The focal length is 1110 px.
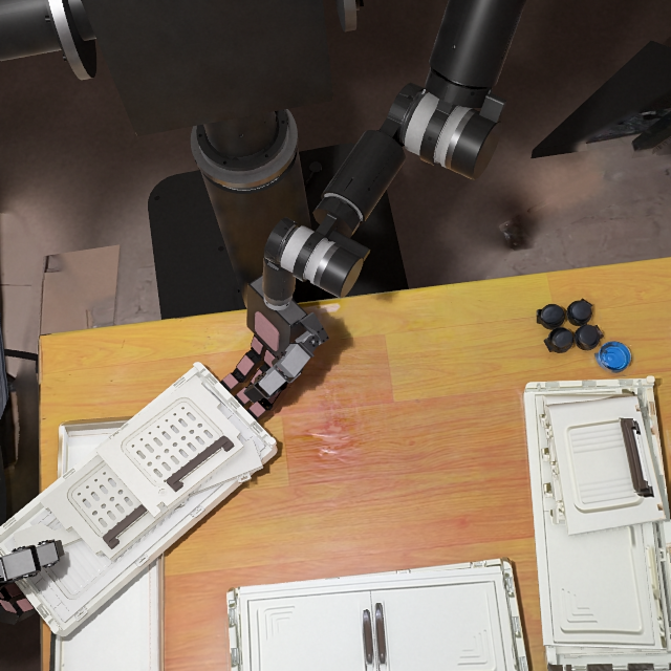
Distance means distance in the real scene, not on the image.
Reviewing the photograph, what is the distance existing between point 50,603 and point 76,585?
0.048m

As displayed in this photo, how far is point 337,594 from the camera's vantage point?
1.852m

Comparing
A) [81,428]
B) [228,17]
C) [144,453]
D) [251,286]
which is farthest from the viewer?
[81,428]

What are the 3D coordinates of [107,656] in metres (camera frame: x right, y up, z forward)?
(-0.386, -0.544, 1.882)

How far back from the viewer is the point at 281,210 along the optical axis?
191.0cm

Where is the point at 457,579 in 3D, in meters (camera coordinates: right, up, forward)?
(0.203, -0.405, 1.849)

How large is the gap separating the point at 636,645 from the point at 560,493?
27.0cm

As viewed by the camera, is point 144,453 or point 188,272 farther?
point 188,272

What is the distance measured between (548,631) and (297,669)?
0.414 meters

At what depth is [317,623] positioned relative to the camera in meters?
1.835

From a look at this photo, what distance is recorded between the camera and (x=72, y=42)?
1391mm

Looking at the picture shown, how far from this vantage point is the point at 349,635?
1.824 m

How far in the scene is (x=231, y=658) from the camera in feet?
6.003

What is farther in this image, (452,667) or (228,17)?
(452,667)

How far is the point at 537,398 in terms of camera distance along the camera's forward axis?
1966 mm

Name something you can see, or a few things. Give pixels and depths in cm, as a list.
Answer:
- rectangular panel (515, 613): 182.9 cm
- perforated side panel (113, 449): 191.5 cm
- white plastic panel (602, 569): 184.2 cm
- black caster wheel (582, 337): 202.7 cm

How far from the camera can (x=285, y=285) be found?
1706 mm

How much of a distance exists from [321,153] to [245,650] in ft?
3.808
